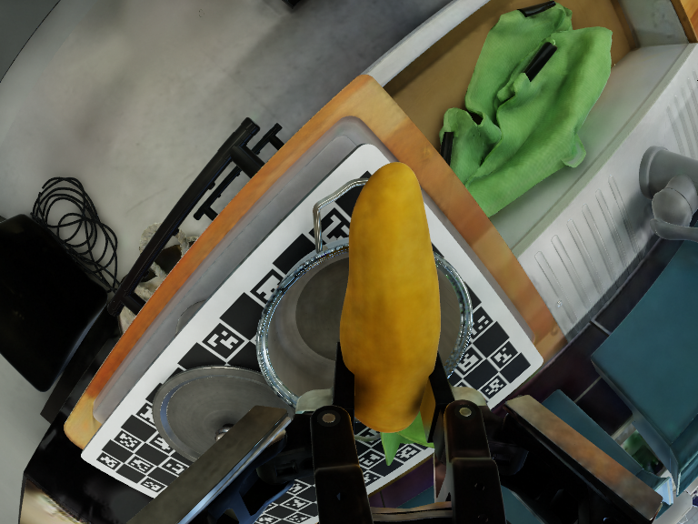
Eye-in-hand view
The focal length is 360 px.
**Question:** Camera distance of the black bar handle near (205,209)? Answer in a sentence.
**Answer:** In this image, the depth of the black bar handle near (205,209) is roughly 564 mm.

**Question:** The orange carrot near (386,387) — depth? Answer in a sentence.
**Answer:** The distance between the lens and the orange carrot near (386,387) is 114 mm.

**Question:** depth of the surface at (93,311) relative to the green cloth near (498,158), how much more
Answer in a sentence.
**Answer:** The surface at (93,311) sits deeper in the scene than the green cloth near (498,158), by 384 mm.

**Question:** Distance of the surface at (278,226) from camera < 400 mm?
**Answer:** yes

**Question:** Depth of the surface at (230,311) from the viewer? Answer in a sentence.
**Answer:** The distance between the lens and the surface at (230,311) is 168 mm.

**Question:** The surface at (166,506) — depth? Answer in a sentence.
**Answer:** The photo places the surface at (166,506) at a depth of 62 mm.

**Question:** What's the additional depth of the surface at (215,49) compared with the surface at (690,113)? Answer in a sentence.
**Answer:** Taking the surface at (690,113) as the reference, the surface at (215,49) is farther away by 406 mm.

